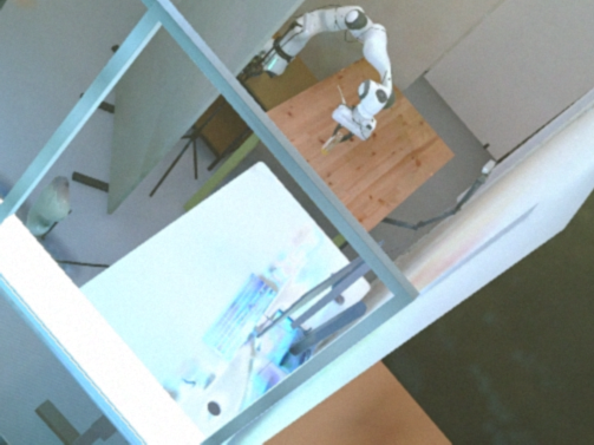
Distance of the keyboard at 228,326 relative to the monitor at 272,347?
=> 0.2 meters
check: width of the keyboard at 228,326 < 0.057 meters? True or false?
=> false
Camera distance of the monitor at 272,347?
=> 4.0 meters
